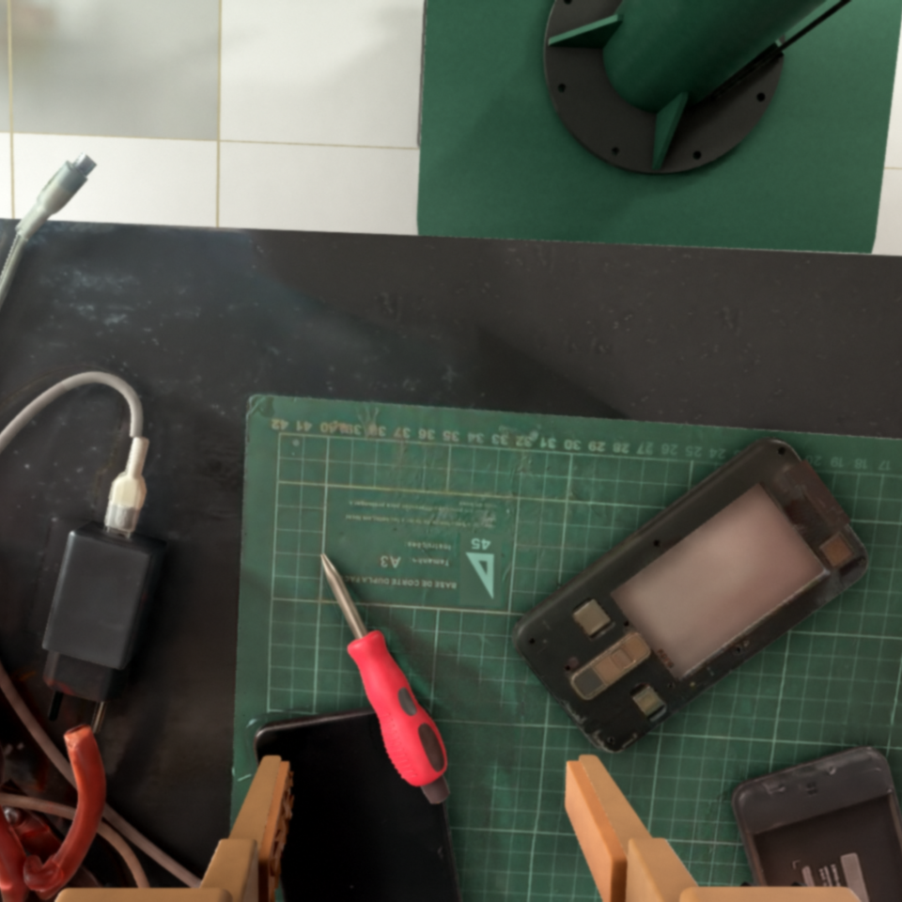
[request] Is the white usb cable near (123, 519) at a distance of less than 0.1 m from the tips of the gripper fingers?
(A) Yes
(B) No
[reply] (B) No
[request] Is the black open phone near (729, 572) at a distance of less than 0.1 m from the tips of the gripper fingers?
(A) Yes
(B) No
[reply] (B) No
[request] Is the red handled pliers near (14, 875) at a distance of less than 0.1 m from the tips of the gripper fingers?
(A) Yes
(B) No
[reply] (B) No
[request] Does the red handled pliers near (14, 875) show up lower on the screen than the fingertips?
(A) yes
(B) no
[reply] (A) yes
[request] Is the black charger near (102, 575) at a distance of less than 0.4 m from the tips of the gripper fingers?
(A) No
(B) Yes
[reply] (B) Yes
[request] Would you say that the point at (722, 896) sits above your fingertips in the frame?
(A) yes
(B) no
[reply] (B) no
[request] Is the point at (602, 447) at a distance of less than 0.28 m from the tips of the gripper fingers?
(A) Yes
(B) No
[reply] (A) Yes
